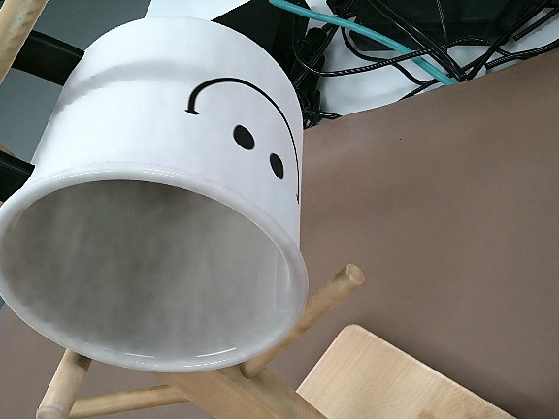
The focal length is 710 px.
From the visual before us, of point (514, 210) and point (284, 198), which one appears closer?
point (284, 198)

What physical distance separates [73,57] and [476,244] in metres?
0.321

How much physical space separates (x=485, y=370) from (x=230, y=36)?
0.274m

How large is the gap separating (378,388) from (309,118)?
32.0 cm

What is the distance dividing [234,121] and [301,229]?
38.4 centimetres

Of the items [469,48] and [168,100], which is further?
[469,48]

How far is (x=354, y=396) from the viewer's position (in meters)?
0.440

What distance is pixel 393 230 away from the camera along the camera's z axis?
0.528 meters

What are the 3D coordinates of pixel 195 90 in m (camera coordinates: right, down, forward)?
(-0.025, -0.035, 0.209)

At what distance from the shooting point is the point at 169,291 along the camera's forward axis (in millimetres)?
263

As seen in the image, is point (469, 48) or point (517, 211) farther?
point (469, 48)

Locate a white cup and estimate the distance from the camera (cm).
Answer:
(208, 194), 18.2 cm

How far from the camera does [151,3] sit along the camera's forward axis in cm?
118.3

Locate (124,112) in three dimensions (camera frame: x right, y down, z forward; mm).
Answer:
(-44, -28, 199)

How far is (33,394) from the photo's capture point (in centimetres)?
66.1

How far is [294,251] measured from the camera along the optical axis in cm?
19.7

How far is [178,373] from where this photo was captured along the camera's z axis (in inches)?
12.10

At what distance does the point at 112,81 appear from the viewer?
212 millimetres
